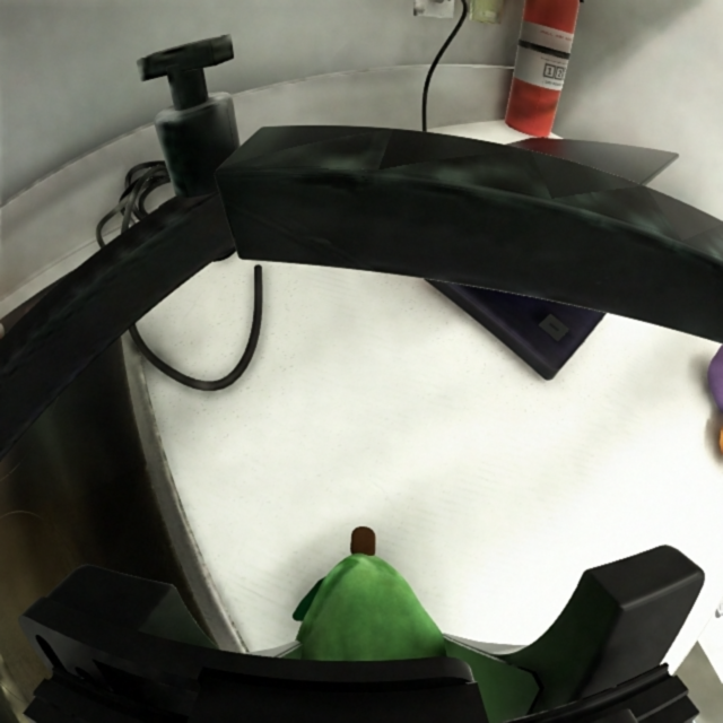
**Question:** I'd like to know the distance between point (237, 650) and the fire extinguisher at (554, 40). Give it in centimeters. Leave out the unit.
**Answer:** 73.0

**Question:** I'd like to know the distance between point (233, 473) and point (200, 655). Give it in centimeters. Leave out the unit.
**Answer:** 18.1

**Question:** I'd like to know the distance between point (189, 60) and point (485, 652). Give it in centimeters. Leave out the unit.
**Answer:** 19.4

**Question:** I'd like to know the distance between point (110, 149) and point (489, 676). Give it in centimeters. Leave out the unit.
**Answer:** 47.4

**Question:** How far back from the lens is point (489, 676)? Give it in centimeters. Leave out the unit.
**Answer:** 6.6

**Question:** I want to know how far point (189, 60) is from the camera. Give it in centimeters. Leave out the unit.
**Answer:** 8.1

